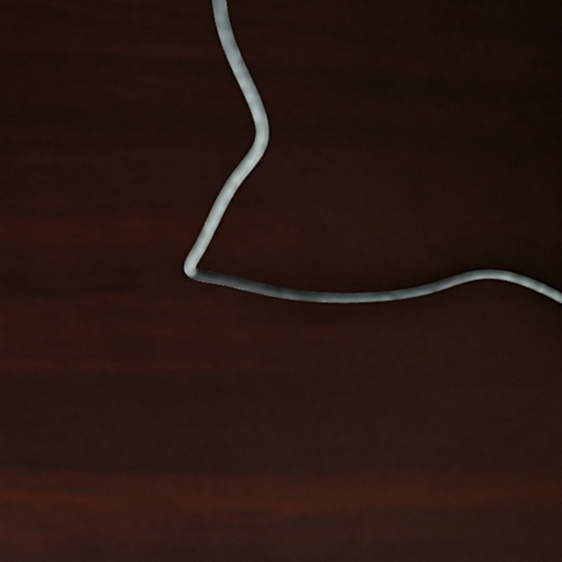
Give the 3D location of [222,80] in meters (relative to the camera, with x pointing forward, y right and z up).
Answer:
(0.297, -0.026, 0.088)

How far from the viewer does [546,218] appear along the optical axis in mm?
304

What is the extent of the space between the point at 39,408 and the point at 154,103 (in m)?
0.136

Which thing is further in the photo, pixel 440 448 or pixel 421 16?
pixel 421 16

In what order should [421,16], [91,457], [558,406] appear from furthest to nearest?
[421,16], [558,406], [91,457]

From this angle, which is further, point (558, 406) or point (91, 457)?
point (558, 406)

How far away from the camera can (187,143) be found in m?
0.291

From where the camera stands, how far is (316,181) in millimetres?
295

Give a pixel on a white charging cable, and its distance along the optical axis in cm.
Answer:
(251, 161), 20.0 cm

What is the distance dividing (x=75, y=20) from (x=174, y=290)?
0.412ft

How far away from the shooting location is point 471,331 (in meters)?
0.292

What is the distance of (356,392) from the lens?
283 millimetres

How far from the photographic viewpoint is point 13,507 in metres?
0.262

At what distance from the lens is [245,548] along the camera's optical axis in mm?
269

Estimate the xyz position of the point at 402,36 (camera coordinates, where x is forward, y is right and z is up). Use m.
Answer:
(0.310, 0.055, 0.112)

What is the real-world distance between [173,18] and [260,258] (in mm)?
114

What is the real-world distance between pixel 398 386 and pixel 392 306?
0.034 m

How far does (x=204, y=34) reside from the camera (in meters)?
0.299
